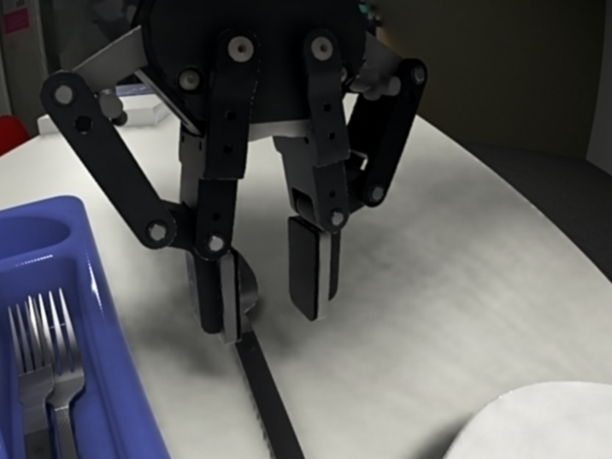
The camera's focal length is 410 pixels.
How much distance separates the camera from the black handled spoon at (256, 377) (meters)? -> About 0.177 m
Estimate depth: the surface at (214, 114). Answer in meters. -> About 0.108 m
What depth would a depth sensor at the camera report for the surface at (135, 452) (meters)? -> About 0.096 m
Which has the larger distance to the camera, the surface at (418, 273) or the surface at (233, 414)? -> The surface at (418, 273)
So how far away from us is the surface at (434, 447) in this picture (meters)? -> About 0.156 m
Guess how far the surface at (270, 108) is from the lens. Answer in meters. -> About 0.120 m
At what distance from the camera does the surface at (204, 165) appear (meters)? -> About 0.112 m
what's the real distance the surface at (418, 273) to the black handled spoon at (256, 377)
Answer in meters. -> About 0.149 m
